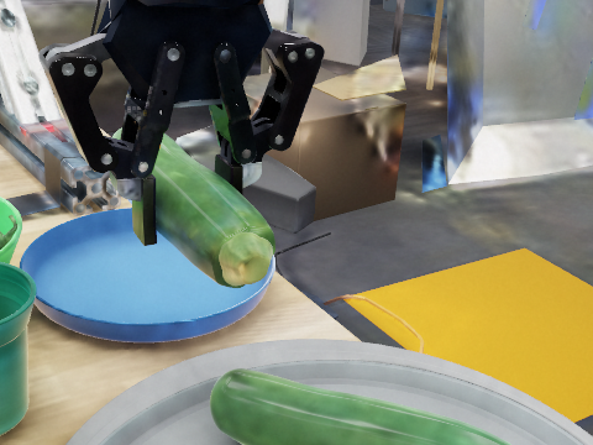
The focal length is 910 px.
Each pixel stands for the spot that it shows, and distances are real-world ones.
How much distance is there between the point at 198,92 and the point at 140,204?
6.4cm

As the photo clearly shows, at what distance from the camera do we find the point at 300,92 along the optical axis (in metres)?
0.47

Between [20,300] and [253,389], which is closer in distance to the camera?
[253,389]

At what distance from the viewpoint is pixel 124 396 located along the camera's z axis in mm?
539

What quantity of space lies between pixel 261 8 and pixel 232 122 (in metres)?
0.06

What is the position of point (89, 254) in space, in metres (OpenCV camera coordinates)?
(-0.162, 0.025, 0.715)

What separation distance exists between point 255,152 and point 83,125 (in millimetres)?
89

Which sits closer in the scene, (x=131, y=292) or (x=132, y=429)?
(x=132, y=429)

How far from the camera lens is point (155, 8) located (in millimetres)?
416

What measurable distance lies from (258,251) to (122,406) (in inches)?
7.36

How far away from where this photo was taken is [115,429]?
1.685ft

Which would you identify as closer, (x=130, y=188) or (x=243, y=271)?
(x=243, y=271)

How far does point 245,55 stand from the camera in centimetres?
44.6

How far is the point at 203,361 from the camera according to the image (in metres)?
0.58

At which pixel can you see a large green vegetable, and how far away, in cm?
(229,224), 41.5 cm

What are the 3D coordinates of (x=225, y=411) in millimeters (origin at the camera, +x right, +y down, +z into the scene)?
(-39, 103, 497)

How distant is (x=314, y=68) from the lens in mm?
463

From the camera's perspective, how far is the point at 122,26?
0.41 meters
